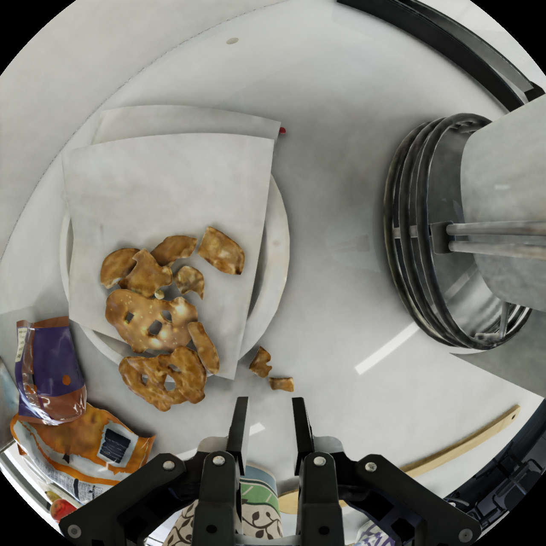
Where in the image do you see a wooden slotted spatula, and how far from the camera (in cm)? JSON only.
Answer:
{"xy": [411, 470], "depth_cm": 12.9}

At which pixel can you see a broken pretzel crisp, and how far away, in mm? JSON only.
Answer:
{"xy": [147, 275], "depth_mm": 107}

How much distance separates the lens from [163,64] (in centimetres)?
11.0

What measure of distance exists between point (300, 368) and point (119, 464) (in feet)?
0.56

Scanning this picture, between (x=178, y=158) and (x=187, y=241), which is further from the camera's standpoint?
(x=187, y=241)

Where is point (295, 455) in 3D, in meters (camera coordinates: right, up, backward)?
(0.010, -0.079, -0.078)

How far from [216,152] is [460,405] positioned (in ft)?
0.83

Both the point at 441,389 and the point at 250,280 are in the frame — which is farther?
the point at 441,389

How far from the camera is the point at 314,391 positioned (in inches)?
5.07

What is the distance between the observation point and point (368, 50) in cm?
10.6

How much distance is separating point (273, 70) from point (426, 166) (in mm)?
112

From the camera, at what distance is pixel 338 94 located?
0.366 feet

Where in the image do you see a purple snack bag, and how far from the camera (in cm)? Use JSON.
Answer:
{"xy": [39, 356], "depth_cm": 10.1}

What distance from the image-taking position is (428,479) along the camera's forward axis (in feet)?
0.46

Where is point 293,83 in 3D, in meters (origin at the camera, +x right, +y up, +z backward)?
(0.013, 0.119, -0.112)

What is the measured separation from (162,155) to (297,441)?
134mm

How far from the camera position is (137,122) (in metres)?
0.10

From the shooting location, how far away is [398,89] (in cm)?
10.9

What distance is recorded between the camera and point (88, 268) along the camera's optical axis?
0.366 feet

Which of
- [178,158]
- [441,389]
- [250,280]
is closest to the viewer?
[178,158]
